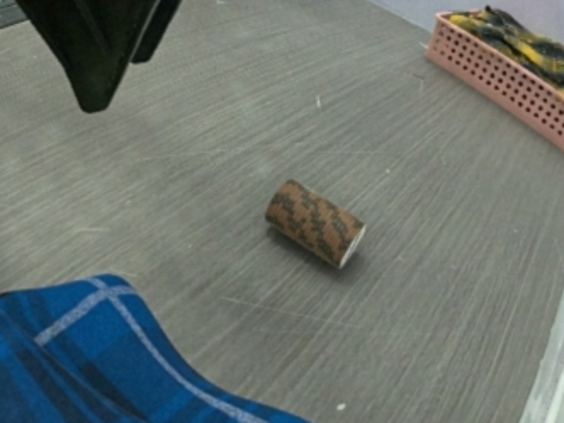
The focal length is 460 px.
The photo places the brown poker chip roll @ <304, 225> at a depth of 33cm.
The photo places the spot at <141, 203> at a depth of 35cm.
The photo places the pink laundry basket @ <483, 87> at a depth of 64cm.
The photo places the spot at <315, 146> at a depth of 45cm.
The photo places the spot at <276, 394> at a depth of 26cm.
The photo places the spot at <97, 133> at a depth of 40cm.
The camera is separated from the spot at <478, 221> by 42cm.
